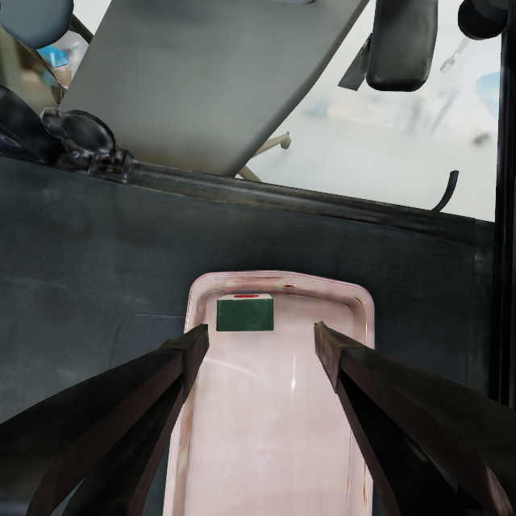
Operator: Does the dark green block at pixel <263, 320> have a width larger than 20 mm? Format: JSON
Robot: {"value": true}
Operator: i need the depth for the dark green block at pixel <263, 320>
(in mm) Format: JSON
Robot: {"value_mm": 121}
